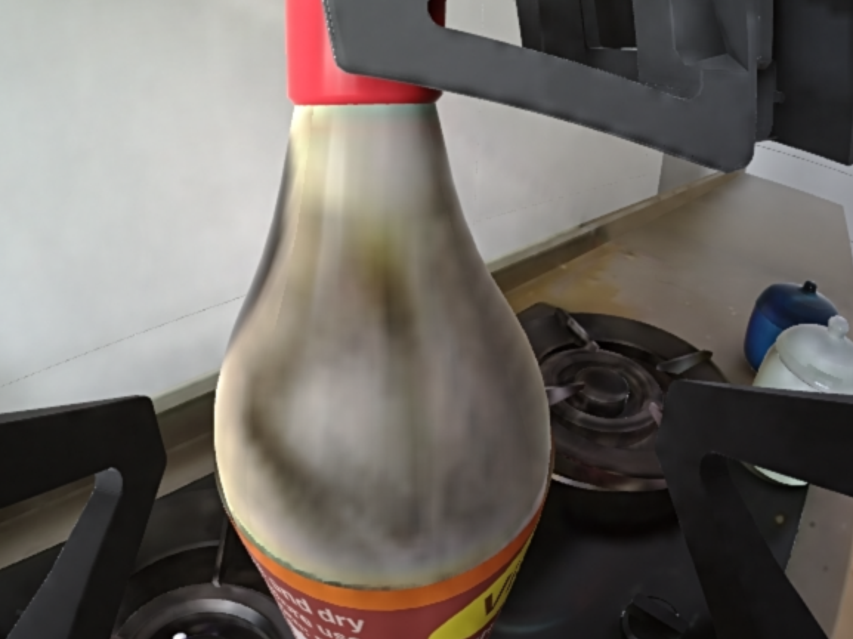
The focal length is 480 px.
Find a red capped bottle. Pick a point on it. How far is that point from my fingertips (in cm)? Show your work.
Where the fingertips would meet: pixel (408, 432), depth ≈ 7.6 cm
Red capped bottle: pixel (391, 401), depth ≈ 8.2 cm
Forward = object depth − fingertip depth = 8.2 − 7.6 = 0.6 cm
Right of the fingertips ≈ -0.3 cm
Down from the fingertips ≈ -0.4 cm
Total distance = √(forward² + right² + down²) = √(0.6² + (-0.3)² + (-0.4)²) = 0.8 cm
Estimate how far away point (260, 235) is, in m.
0.412
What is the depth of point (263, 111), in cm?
36.8
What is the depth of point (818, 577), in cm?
24.9
